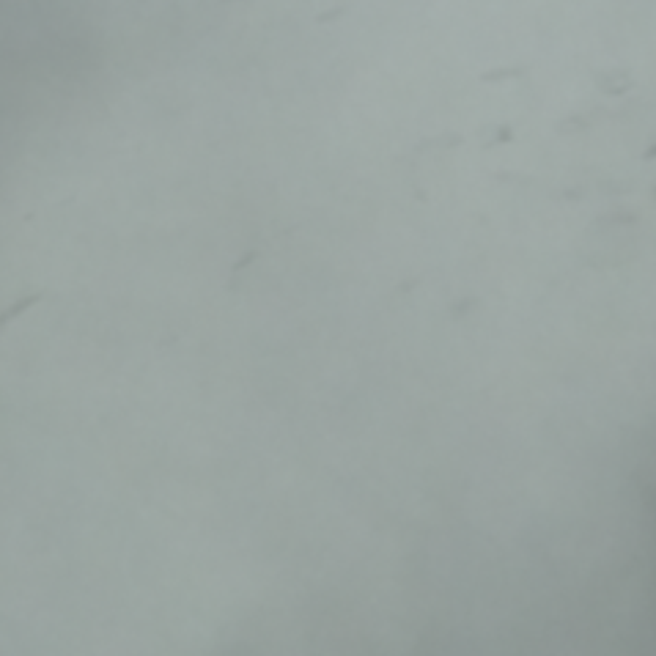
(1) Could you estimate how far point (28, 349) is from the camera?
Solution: Estimated at 239mm.
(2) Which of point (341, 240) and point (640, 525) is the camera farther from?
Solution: I'd go with point (341, 240).
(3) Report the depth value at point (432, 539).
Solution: Close to 193mm.
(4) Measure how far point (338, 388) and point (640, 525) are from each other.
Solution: roughly 56mm
